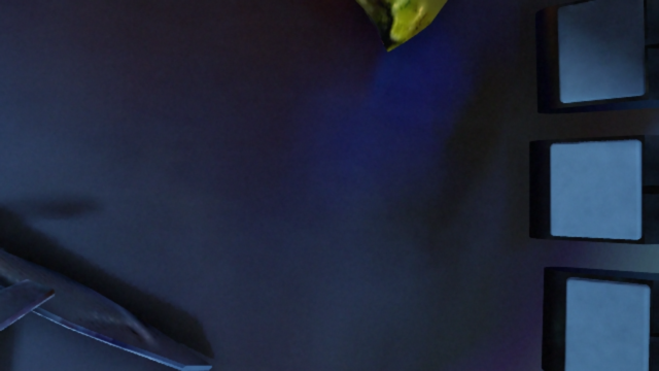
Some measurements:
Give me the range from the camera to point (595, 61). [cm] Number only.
15.3
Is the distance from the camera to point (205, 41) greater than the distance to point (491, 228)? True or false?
False.
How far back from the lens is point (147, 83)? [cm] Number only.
13.5
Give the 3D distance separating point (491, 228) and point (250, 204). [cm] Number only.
9.4
